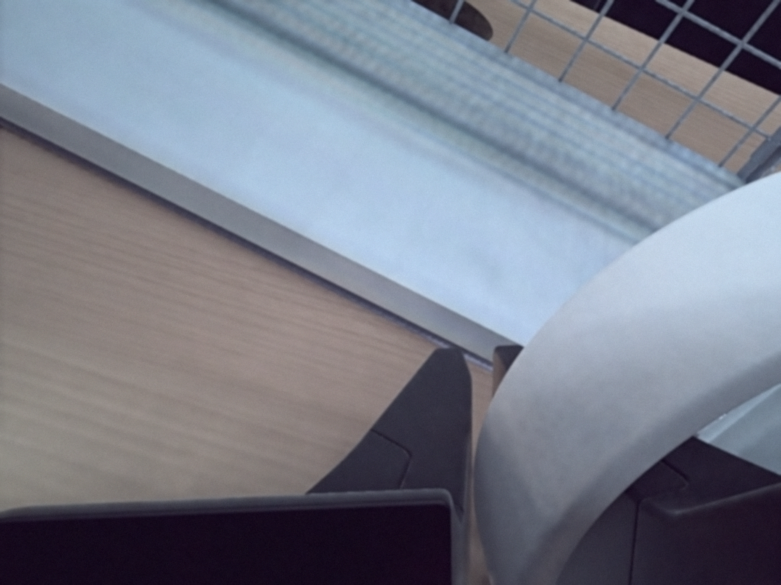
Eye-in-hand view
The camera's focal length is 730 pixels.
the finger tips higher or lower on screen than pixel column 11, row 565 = higher
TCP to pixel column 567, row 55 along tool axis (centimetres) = 27.7
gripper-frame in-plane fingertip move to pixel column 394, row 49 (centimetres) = 0.9 to the left; 4.0 up
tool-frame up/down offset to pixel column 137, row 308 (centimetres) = 1.0 down
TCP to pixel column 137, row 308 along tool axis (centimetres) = 5.4
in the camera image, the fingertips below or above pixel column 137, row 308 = below
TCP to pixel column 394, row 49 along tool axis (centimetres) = 17.4
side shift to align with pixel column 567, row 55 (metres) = 0.078 to the right
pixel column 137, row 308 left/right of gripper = left
